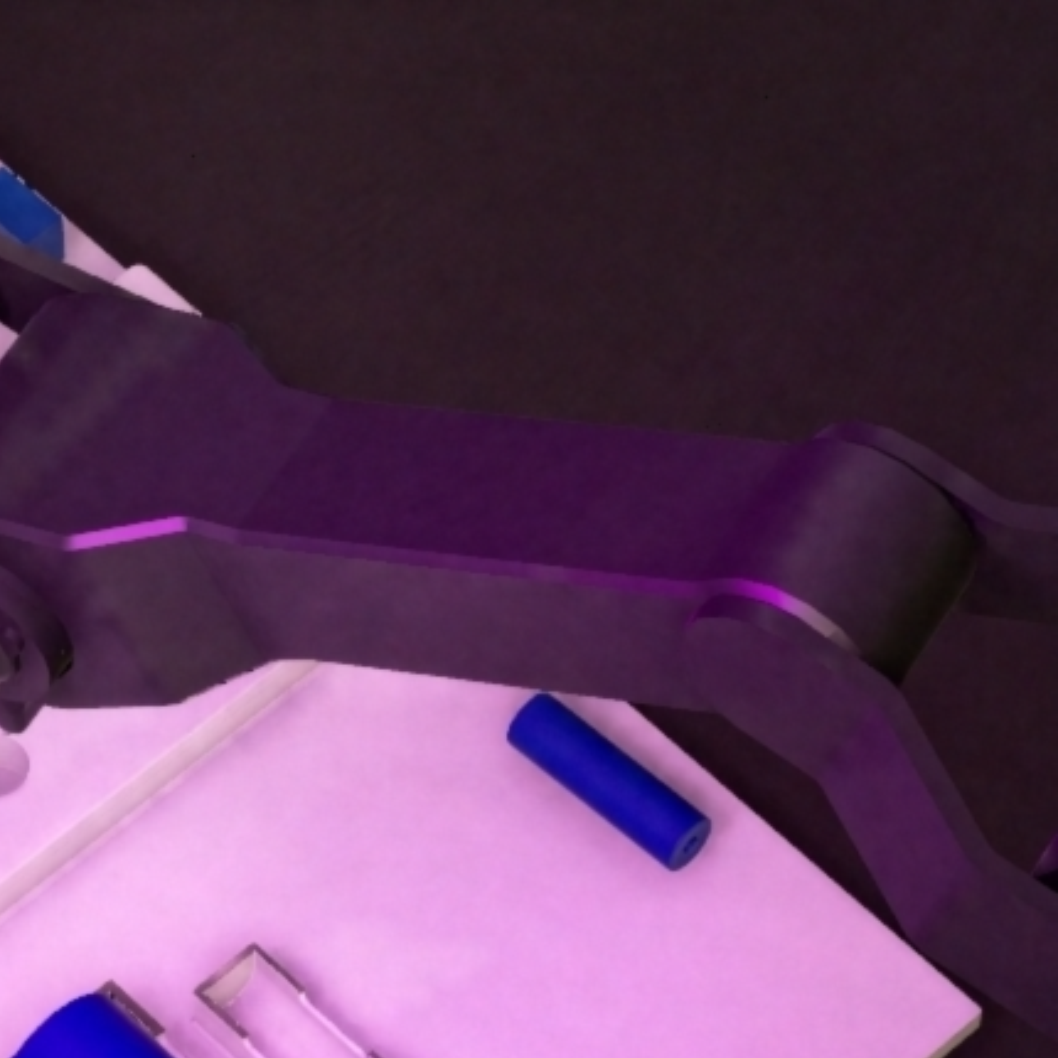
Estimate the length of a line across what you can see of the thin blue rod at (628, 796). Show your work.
True span ~ 5.2 cm
Opposite edges: (519, 711), (698, 851)
Apparent span = sqrt((698 - 519)**2 + (851 - 711)**2) = 227 px
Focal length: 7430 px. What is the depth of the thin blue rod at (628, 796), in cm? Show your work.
Distance from the camera = focal length * true span / apparent span = 7430 * 5.2 / 227 = 170.2 cm
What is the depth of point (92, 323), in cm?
143.2
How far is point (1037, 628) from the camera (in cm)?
169.2
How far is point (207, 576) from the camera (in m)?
1.394
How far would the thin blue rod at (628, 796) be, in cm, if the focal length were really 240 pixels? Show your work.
Distance from the camera = focal length * true span / apparent span = 240 * 5.2 / 227 = 5.5 cm
